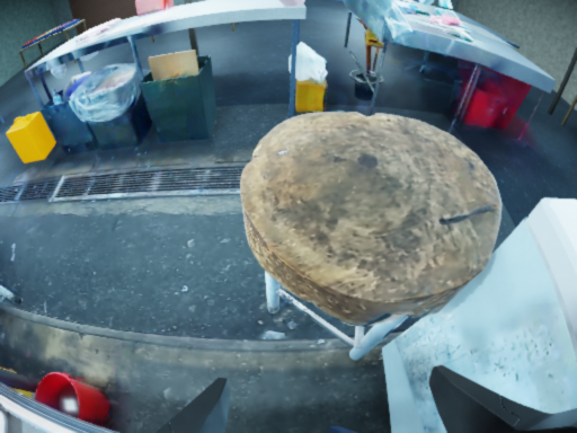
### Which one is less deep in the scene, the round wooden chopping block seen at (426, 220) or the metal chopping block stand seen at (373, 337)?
round wooden chopping block

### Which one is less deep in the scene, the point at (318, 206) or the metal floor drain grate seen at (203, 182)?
point at (318, 206)

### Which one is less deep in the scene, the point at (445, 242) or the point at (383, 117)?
point at (445, 242)

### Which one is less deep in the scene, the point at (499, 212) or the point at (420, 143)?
point at (499, 212)

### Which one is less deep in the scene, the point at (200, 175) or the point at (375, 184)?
point at (375, 184)

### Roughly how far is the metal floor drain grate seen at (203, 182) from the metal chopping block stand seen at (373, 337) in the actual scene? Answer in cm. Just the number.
135.8

